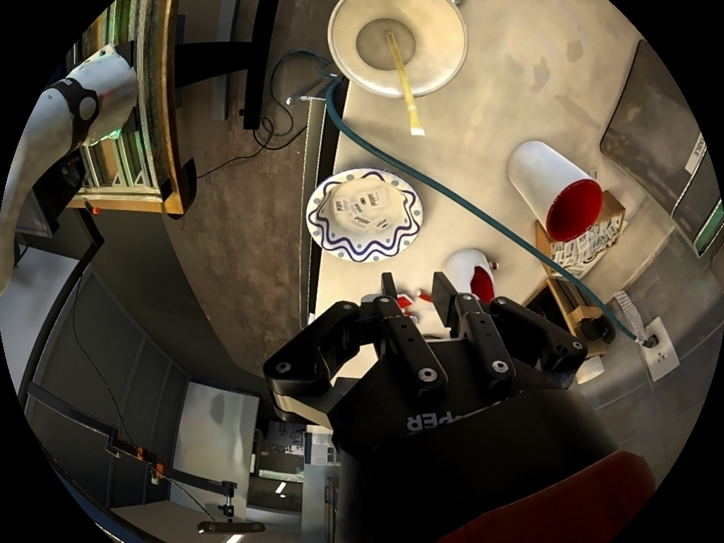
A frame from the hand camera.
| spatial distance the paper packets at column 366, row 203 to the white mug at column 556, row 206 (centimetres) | 26.1 |
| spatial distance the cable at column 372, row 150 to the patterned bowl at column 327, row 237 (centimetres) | 14.1 |
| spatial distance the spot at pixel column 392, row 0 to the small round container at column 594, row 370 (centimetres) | 62.4 |
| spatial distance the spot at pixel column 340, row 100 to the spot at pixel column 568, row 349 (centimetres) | 35.7 |
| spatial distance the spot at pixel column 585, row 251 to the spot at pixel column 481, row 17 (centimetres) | 36.6 |
